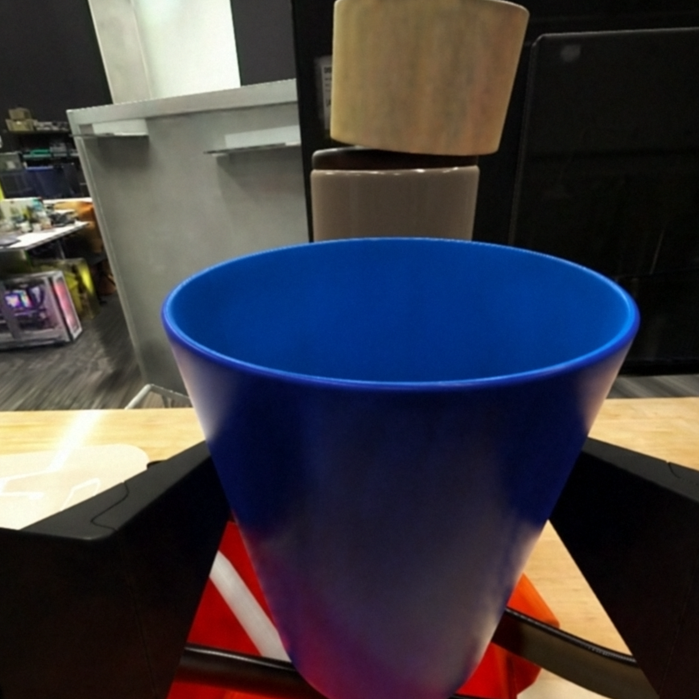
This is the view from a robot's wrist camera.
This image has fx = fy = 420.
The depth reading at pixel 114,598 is 5 centimeters.
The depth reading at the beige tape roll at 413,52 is 13 centimeters.
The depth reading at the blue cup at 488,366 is 11 centimeters.
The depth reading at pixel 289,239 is 127 centimeters.
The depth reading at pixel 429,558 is 6 centimeters.
